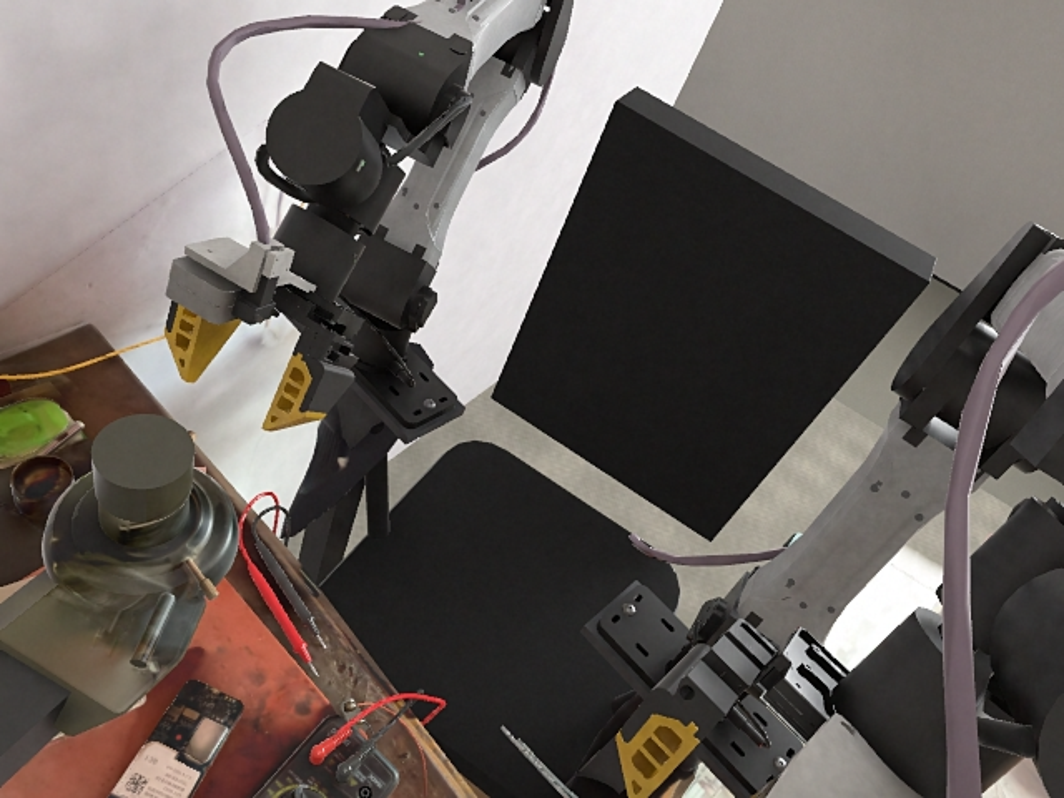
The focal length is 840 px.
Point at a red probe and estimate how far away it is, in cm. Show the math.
Location: (255, 571)
Endpoints: (251, 563), (317, 676)
Size in the image = √((317 − 251)² + (676 − 563)²) = 131 px
Physical size ≈ 11.0 cm
Distance = focal length × physical size / size in the image = 840 × 11.0 / 131 = 70.5 cm
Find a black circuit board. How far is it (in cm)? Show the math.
Location: (187, 742)
Endpoints: (151, 733), (207, 771)
Size in the image = √((207 − 151)² + (771 − 733)²) = 68 px
Physical size ≈ 4.6 cm
Distance = focal length × physical size / size in the image = 840 × 4.6 / 68 = 56.8 cm
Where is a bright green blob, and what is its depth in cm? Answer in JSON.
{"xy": [20, 431], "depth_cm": 68.0}
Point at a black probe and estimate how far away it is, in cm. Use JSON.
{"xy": [276, 576], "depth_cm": 69.0}
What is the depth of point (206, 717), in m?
0.581
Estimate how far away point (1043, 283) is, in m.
0.223
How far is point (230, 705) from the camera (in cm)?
59.1
